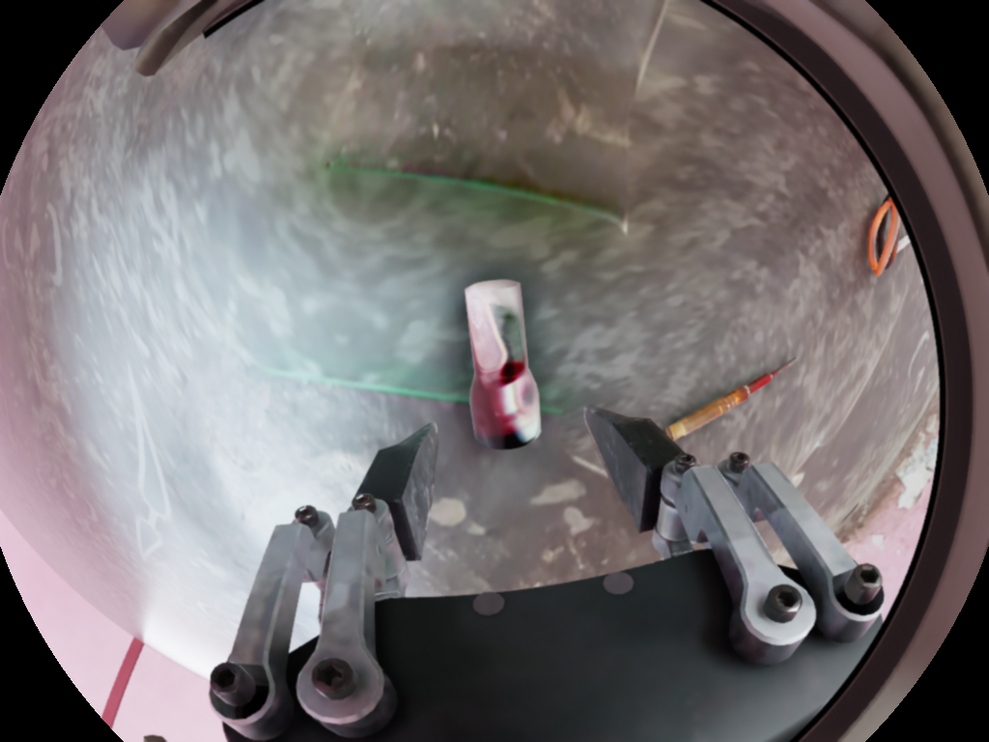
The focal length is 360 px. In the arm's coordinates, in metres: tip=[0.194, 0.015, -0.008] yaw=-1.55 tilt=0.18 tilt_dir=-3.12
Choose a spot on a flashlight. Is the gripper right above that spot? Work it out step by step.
Flashlight: at (510, 412)
Spot straight below the gripper: (505, 382)
Gap right in the image: about 0.001 m
Gap up in the image: about -0.013 m
Image right, in the arm's axes = (cos(yaw), sin(yaw)) = (cos(-1.55), sin(-1.55)) = (0.021, -1.000)
Image up, in the arm's axes = (-sin(yaw), cos(yaw)) = (1.000, 0.021)
Move = gap right * image right + gap up * image up = 0.001 * (0.021, -1.000) + (-0.013) * (1.000, 0.021) = (-0.013, -0.001) m
Target = tip + move = (0.194, 0.015) + (-0.013, -0.001) = (0.181, 0.014) m
Distance to move = sqrt((-0.013)^2 + (-0.001)^2) = 0.013 m
Lined up (within 0.02 m)? 0.013 < 0.02, so yes
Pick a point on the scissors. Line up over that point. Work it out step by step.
Scissors: at (884, 255)
Spot straight below the gripper: (505, 382)
Gap right in the image: about 0.287 m
Gap up in the image: about 0.064 m
Image right, in the arm's axes = (cos(yaw), sin(yaw)) = (cos(-1.55), sin(-1.55)) = (0.021, -1.000)
Image up, in the arm's axes = (-sin(yaw), cos(yaw)) = (1.000, 0.021)
Move = gap right * image right + gap up * image up = 0.287 * (0.021, -1.000) + 0.064 * (1.000, 0.021) = (0.070, -0.286) m
Target = tip + move = (0.194, 0.015) + (0.070, -0.286) = (0.264, -0.271) m
Distance to move = sqrt(0.070^2 + (-0.286)^2) = 0.294 m
Lined up before moving (within 0.02 m)? 0.294 >= 0.02, so no
